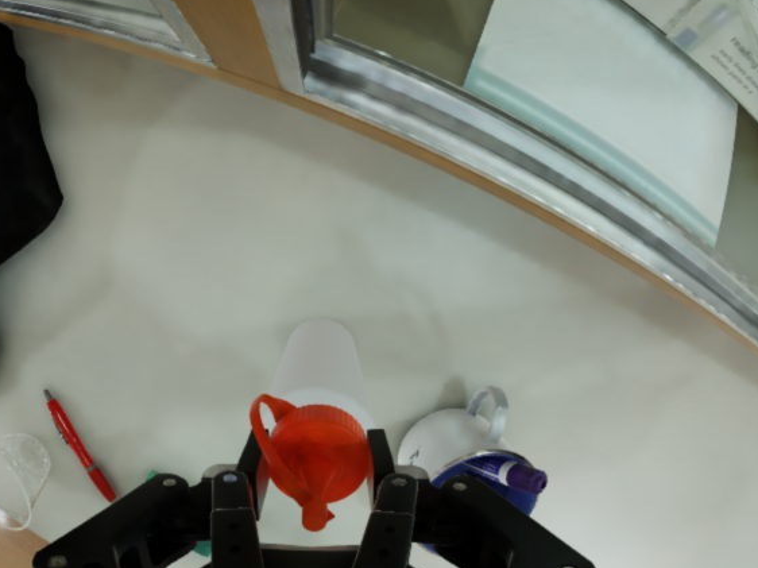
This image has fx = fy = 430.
Aligning the TCP with the red pen requires a shift to the left.
The sideways correction needed to align the end effector with the clear cup located at (23,479) is 26.2 cm left.
In the gripper's forward direction, the gap from the tips to the clear cup located at (23,479) measures 9.4 cm.
In the pointing direction, the distance still to close between the jaws and the red pen is 14.7 cm.
In this camera frame, the fingers aim at the clear cup located at (23,479) once they move down.
